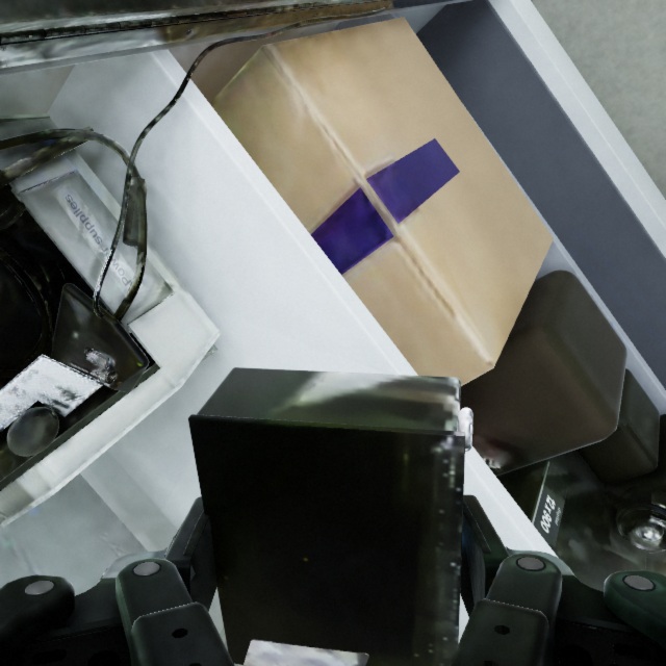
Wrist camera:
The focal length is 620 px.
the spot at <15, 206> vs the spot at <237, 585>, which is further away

the spot at <15, 206>

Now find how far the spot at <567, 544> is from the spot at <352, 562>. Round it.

58 cm

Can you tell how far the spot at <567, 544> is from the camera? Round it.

64 cm

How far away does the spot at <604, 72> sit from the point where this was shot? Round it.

120 cm

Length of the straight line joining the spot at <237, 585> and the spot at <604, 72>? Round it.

131 cm

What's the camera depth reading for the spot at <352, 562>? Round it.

15 cm

